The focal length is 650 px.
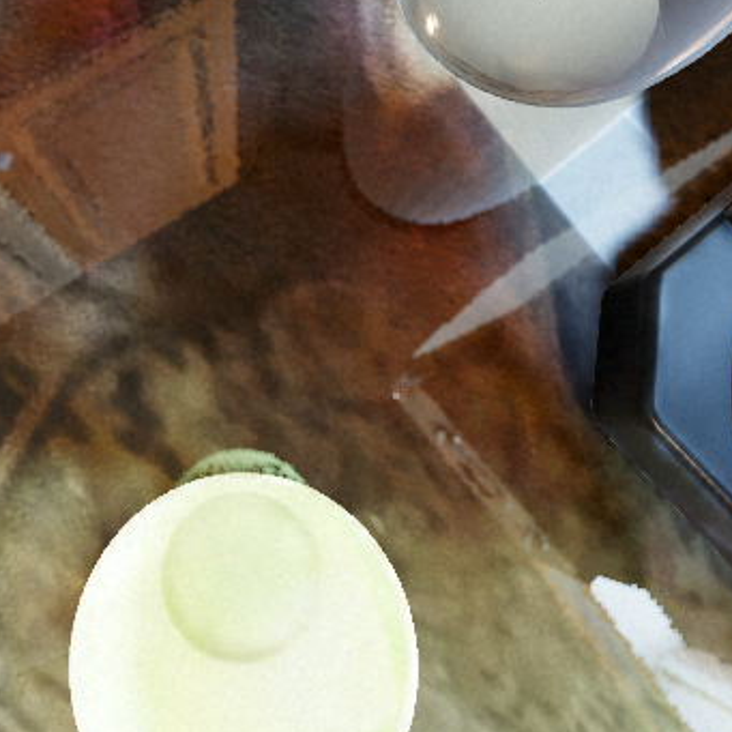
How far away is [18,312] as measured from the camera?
22.6 cm

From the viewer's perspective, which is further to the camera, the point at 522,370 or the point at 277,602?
the point at 522,370

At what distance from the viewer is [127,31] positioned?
24.3 centimetres

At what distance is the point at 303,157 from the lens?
25.3 centimetres

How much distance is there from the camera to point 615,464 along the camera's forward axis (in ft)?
0.868

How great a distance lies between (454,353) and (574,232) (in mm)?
70

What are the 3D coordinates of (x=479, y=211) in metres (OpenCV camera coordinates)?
(0.043, -0.063, 0.265)

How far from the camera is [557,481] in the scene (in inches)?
10.23

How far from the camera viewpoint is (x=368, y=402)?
9.80 inches

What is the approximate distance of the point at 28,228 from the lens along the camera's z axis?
0.229 meters

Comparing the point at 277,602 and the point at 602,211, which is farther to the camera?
the point at 602,211

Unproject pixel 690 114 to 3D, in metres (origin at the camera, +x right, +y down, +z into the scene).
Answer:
(0.131, -0.106, 0.286)

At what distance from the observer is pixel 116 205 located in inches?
9.30

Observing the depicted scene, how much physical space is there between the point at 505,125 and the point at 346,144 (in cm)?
6.6

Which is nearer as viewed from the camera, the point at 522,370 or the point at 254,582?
the point at 254,582

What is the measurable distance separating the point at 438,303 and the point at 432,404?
38mm

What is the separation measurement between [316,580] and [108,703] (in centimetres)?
8.9
